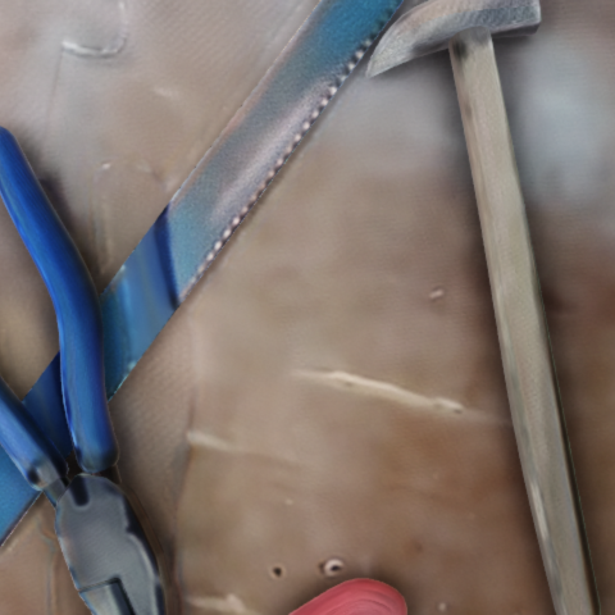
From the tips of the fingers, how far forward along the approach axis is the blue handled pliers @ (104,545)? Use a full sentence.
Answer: Depth-wise, along the approach, the blue handled pliers @ (104,545) lies in front of the fingers by 0.169 metres.
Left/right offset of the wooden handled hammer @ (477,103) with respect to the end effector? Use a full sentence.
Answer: To line the gripper up with the wooden handled hammer @ (477,103), it needs to move 0.040 metres to the right.
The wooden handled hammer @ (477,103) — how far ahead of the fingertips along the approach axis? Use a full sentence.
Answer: To be level with the wooden handled hammer @ (477,103), the gripper must still advance 0.233 metres.
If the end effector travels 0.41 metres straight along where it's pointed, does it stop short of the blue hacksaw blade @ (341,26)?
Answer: no
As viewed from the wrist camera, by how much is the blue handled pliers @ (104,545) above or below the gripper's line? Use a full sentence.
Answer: For the arm to point straight at the blue handled pliers @ (104,545), its up/down shift in the gripper's own frame is 0.175 metres down.
